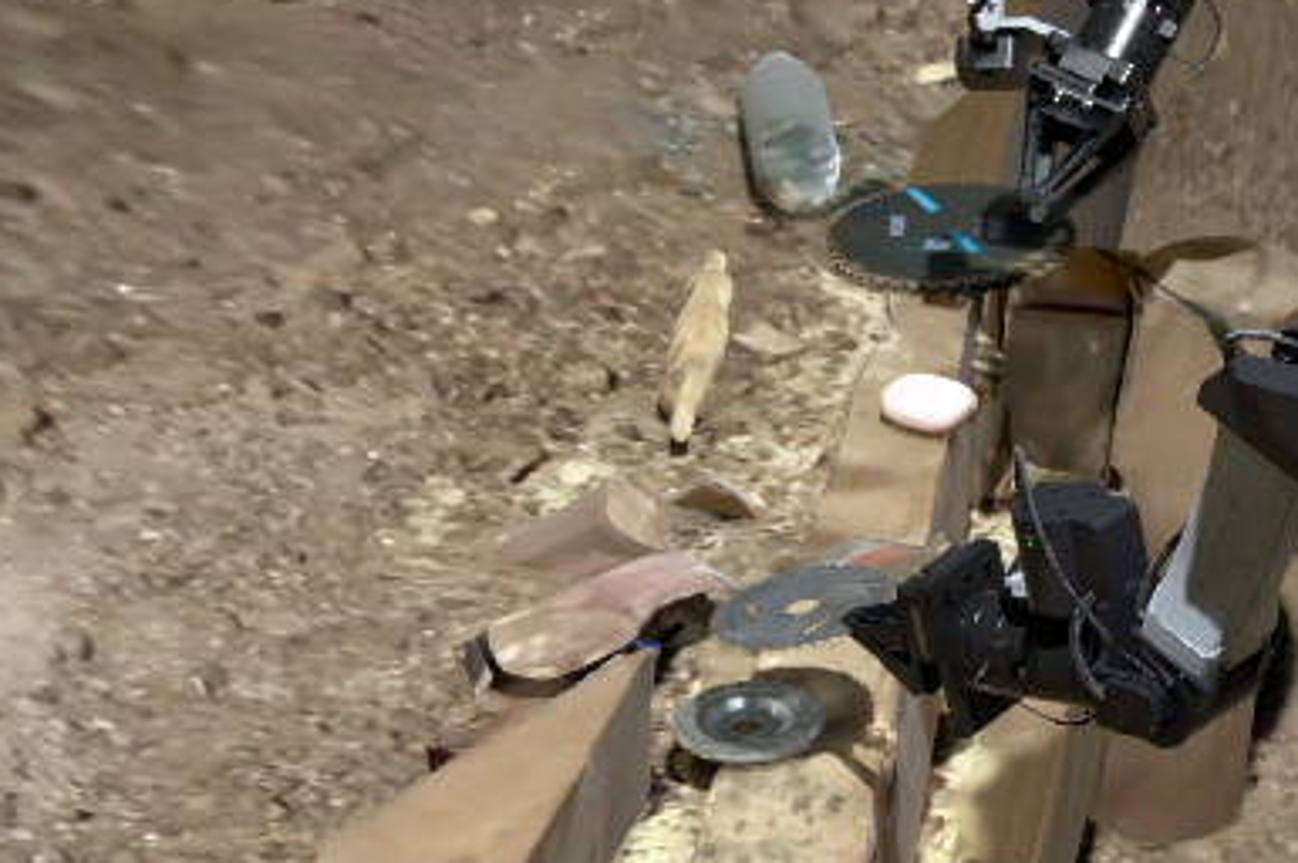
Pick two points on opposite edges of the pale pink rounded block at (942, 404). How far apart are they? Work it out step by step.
Real span ≈ 6.5 cm
Edge pixels: (879, 404), (977, 404)
Span in pixels = 977 − 879 = 98 px
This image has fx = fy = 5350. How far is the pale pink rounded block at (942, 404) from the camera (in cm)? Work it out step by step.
Distance = focal length × real span / span in pixels = 5350 × 6.5 / 98 = 354.8 cm
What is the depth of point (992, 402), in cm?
373.1
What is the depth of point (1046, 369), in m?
3.75
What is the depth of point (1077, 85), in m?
3.41
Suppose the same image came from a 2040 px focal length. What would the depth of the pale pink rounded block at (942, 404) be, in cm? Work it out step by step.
Distance = focal length × real span / span in pixels = 2040 × 6.5 / 98 = 135.3 cm
